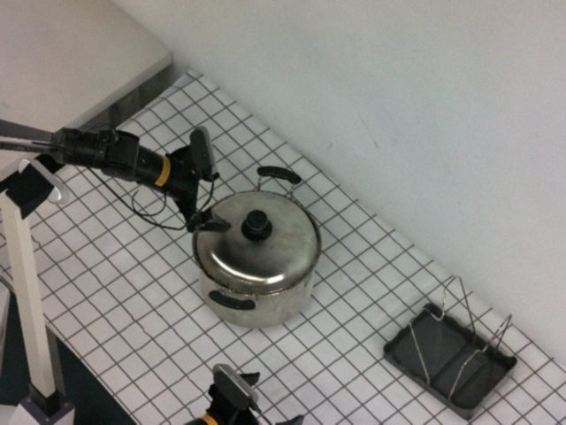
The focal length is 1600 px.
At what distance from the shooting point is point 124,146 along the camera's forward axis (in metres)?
2.487

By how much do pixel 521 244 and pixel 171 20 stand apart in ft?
2.914

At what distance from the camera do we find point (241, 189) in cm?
299.4

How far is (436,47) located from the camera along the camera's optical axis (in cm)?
251.2

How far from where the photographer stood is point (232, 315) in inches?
109.46

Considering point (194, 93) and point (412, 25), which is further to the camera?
point (194, 93)

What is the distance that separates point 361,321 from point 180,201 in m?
0.434

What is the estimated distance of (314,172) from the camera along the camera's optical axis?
9.904 feet

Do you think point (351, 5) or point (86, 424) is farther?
point (86, 424)

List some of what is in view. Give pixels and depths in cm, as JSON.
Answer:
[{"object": "black rack", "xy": [478, 374], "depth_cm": 275.9}, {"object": "silver pot lid", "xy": [257, 234], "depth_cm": 271.7}]

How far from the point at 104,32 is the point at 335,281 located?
75.5 cm

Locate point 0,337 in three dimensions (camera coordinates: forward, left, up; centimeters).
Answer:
(283.6, 50.2, -22.2)

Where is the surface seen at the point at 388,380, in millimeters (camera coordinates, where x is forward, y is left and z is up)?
(2752, -182, -289)

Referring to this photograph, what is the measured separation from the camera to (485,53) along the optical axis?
242.6 centimetres

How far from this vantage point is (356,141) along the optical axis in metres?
2.863

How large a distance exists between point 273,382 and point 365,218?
15.43 inches

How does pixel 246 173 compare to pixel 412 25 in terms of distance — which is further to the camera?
pixel 246 173

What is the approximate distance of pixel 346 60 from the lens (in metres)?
2.733
